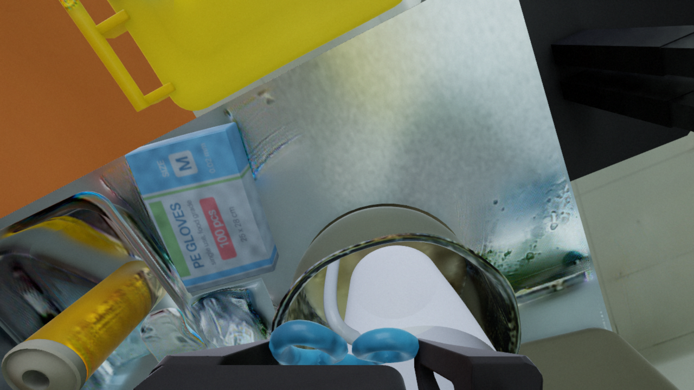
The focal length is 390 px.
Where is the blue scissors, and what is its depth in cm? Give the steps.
Pixel: (379, 345)
Opposite edges: (269, 342), (418, 342)
Apparent span = 418 - 269 = 149 px
True span ~ 6.2 cm
Depth = focal length * true span / apparent span = 390 * 6.2 / 149 = 16.2 cm
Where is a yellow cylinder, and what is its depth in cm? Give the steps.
Pixel: (98, 316)
Opposite edges: (65, 309), (104, 360)
Apparent span = sqrt((104 - 65)**2 + (360 - 309)**2) = 64 px
True span ~ 6.2 cm
Depth = focal length * true span / apparent span = 390 * 6.2 / 64 = 37.8 cm
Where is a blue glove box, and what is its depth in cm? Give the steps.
Pixel: (226, 235)
Opposite edges: (179, 135), (226, 283)
Apparent span = sqrt((226 - 179)**2 + (283 - 135)**2) = 155 px
True span ~ 16.9 cm
Depth = focal length * true span / apparent span = 390 * 16.9 / 155 = 42.5 cm
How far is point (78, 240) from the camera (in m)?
0.462
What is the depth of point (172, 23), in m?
0.554
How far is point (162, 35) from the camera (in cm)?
56.9
